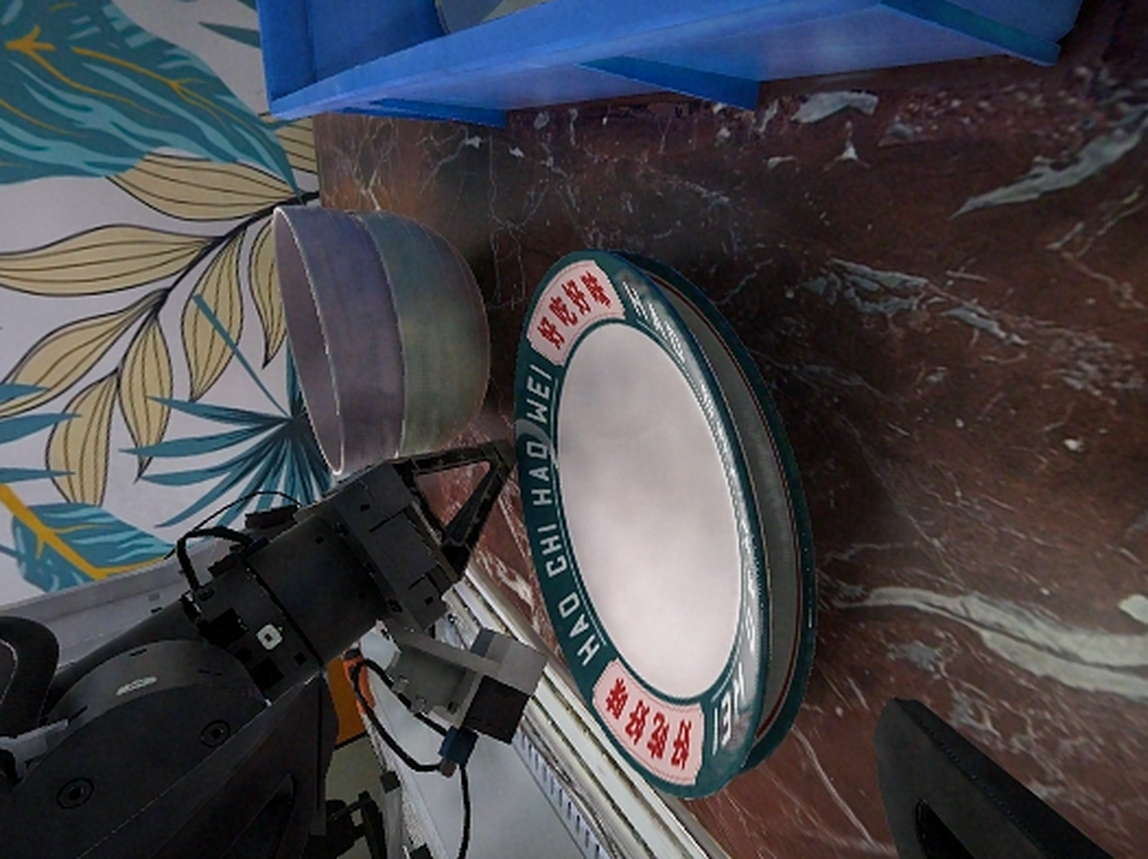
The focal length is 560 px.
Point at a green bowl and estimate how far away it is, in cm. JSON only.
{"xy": [451, 368], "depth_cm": 30.2}
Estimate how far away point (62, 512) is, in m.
0.676
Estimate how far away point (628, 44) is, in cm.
9.0
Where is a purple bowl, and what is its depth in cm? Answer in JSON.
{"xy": [348, 293], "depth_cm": 26.8}
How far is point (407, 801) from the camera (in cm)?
80.9
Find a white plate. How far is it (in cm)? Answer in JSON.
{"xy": [604, 414], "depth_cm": 24.2}
